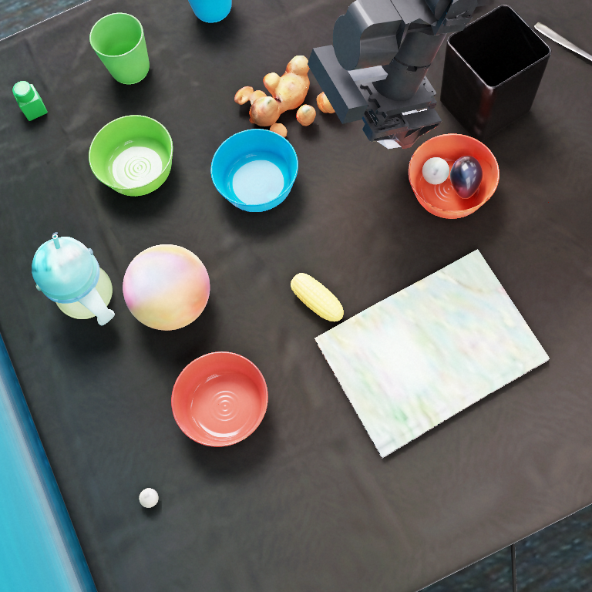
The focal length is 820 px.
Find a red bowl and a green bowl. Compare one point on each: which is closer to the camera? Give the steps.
Red bowl: pixel (207, 396), depth ≈ 103.6 cm
Green bowl: pixel (117, 160), depth ≈ 117.2 cm
Compare the depths: 103.6 < 117.2
Closer: red bowl
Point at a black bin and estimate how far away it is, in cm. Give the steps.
Position in the image: (496, 68)
Edges: (447, 109), (536, 32)
Size in pixels = √((536 - 447)² + (109 - 32)²) = 118 px
Physical size ≈ 15.7 cm
Depth = focal length · physical size / size in pixels = 820 · 15.7 / 118 = 109.1 cm
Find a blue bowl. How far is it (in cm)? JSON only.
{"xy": [269, 169], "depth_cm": 114.8}
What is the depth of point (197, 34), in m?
1.247
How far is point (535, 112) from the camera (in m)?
1.155
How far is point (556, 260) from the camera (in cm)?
107.2
